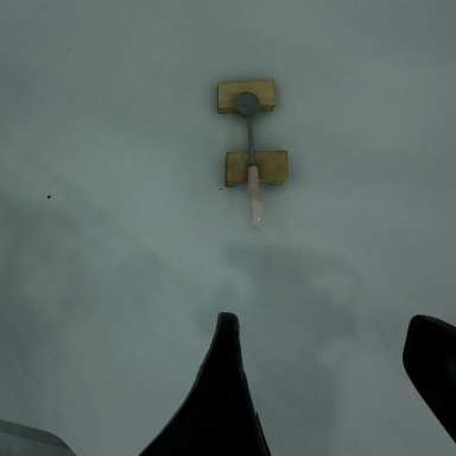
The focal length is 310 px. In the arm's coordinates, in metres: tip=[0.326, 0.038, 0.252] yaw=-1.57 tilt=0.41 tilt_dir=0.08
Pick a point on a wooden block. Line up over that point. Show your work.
Wooden block: pixel (259, 89)
Going straight down, the gripper lands at: (246, 290)
Offset right in the picture: about 0.014 m
Offset up in the picture: about 0.213 m
Picture right, in the arm's axes = (cos(yaw), sin(yaw)) = (cos(-1.57), sin(-1.57)) = (0.001, -1.000)
Picture up, in the arm's axes = (-sin(yaw), cos(yaw)) = (1.000, 0.001)
Move = offset right * picture right + offset up * picture up = 0.014 * (0.001, -1.000) + 0.213 * (1.000, 0.001) = (0.213, -0.014) m
Target = tip + move = (0.326, 0.038) + (0.213, -0.014) = (0.539, 0.024) m
Length of the move = sqrt(0.213^2 + (-0.014)^2) = 0.213 m
Already lined up (within 0.02 m)? 0.213 >= 0.02, so no
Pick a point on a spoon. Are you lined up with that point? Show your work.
Spoon: pixel (249, 107)
Going straight down, the gripper lands at: (246, 290)
Offset right in the picture: about 0.003 m
Offset up in the picture: about 0.191 m
Picture right, in the arm's axes = (cos(yaw), sin(yaw)) = (cos(-1.57), sin(-1.57)) = (0.001, -1.000)
Picture up, in the arm's axes = (-sin(yaw), cos(yaw)) = (1.000, 0.001)
Move = offset right * picture right + offset up * picture up = 0.003 * (0.001, -1.000) + 0.191 * (1.000, 0.001) = (0.191, -0.003) m
Target = tip + move = (0.326, 0.038) + (0.191, -0.003) = (0.517, 0.035) m
Length of the move = sqrt(0.191^2 + (-0.003)^2) = 0.191 m
Lined up (within 0.02 m)? 0.191 >= 0.02, so no
